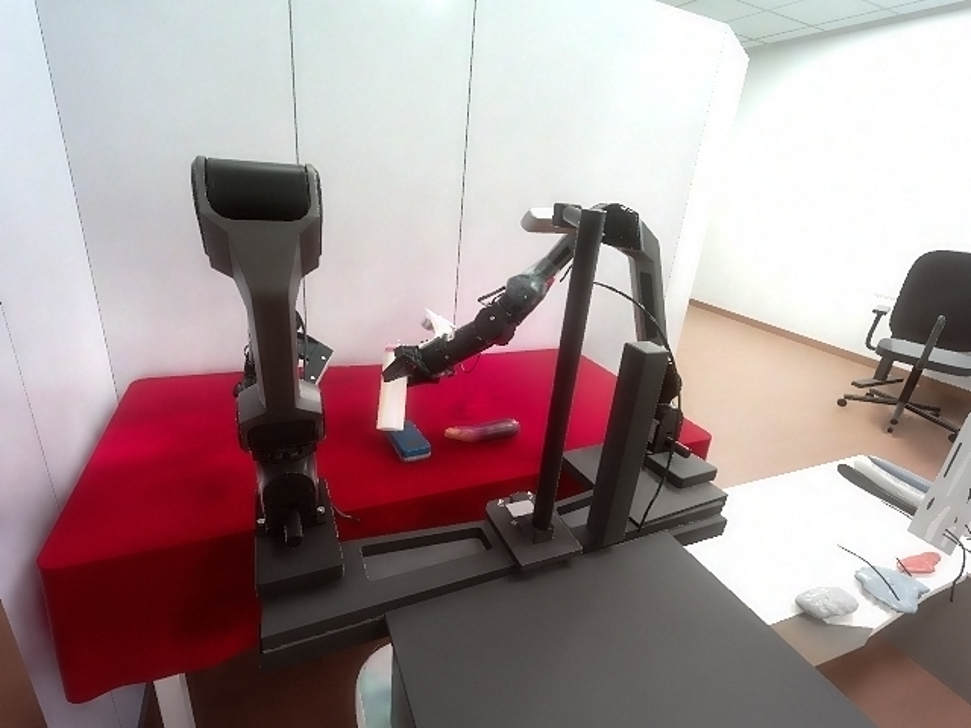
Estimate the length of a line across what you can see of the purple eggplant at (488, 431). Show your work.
Real span ≈ 14.1 cm
Endpoints: (452, 438), (520, 426)
Span in pixels = √((520 − 452)² + (438 − 426)²) = 69 px
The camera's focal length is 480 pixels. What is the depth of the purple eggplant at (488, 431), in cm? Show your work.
Distance from the camera = focal length × real span ÷ span in pixels = 480 × 14.1 ÷ 69 = 98.1 cm
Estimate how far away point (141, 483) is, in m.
0.75
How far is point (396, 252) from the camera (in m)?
1.24
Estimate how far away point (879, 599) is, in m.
1.18
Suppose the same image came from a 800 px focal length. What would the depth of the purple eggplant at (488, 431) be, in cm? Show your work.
Distance from the camera = focal length × real span ÷ span in pixels = 800 × 14.1 ÷ 69 = 163.5 cm
